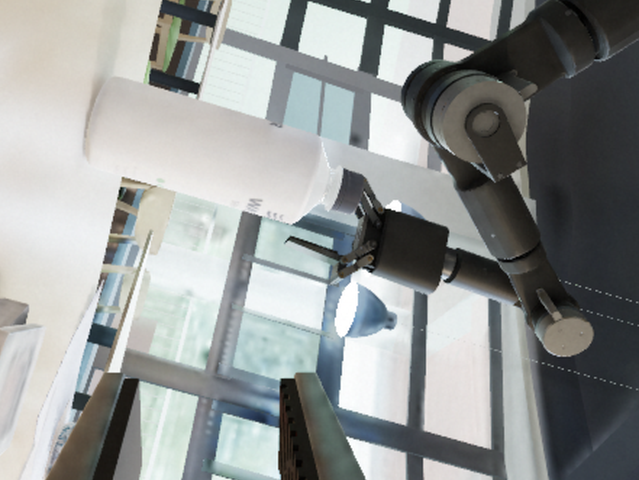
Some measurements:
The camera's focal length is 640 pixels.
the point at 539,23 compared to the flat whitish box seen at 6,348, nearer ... The flat whitish box seen at 6,348.
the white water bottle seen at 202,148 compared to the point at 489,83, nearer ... The white water bottle seen at 202,148.
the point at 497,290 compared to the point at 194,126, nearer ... The point at 194,126.
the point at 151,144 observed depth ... 41 centimetres.
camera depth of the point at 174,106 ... 41 centimetres.
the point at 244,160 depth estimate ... 42 centimetres.
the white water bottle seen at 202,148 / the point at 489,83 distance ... 28 centimetres.
